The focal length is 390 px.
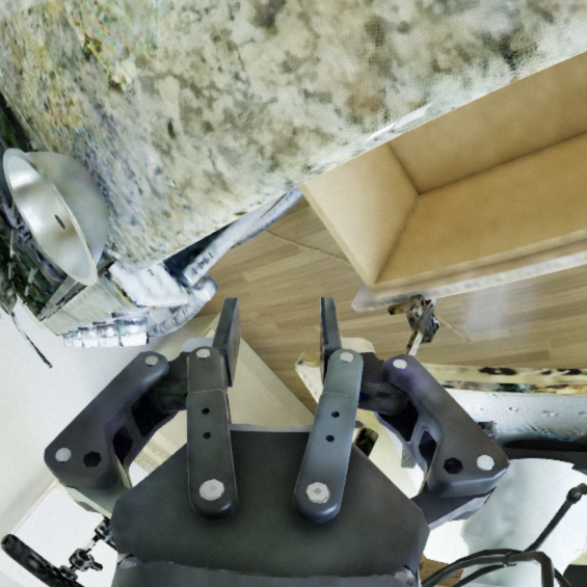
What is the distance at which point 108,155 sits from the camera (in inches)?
9.87

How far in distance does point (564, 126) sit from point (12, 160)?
66.9 centimetres

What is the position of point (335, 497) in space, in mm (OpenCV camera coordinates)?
(10, 50, 86)

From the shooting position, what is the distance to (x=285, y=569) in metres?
0.074

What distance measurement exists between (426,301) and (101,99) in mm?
400

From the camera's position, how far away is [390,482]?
0.313ft

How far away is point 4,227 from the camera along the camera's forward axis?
1.690ft

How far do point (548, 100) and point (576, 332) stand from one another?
109.3cm

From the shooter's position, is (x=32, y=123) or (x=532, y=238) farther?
(x=532, y=238)

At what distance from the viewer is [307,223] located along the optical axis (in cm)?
147.8

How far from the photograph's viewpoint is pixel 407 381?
0.402ft

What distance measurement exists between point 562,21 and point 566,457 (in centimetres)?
40.9

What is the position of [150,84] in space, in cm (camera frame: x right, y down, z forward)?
(-8.2, -11.6, 18.4)

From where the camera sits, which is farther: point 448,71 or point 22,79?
point 22,79

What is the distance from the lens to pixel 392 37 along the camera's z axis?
0.371 feet

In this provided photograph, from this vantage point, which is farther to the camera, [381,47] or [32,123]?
[32,123]

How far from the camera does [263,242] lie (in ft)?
5.535

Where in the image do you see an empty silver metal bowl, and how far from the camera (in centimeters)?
(77,203), 24.9 centimeters
